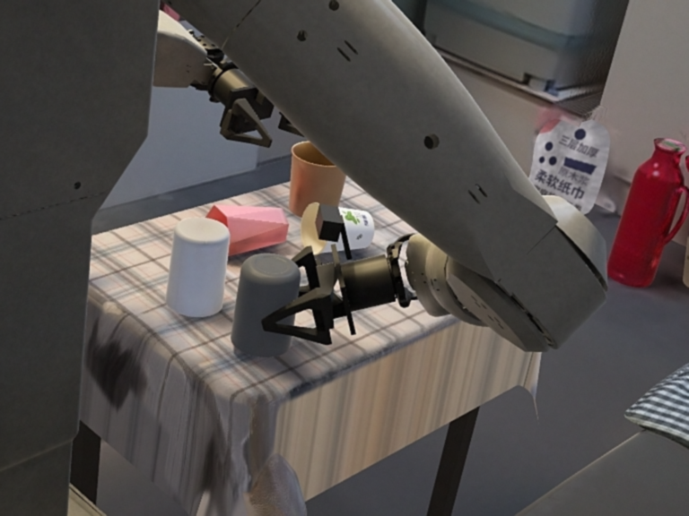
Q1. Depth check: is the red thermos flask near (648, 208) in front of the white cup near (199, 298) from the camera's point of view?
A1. no

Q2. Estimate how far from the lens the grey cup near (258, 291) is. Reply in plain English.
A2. The distance from the camera to the grey cup near (258, 291) comes out to 1286 mm.

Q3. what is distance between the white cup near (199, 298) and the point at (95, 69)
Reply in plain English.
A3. Measured in 3D, the distance from the white cup near (199, 298) to the point at (95, 69) is 418 mm.

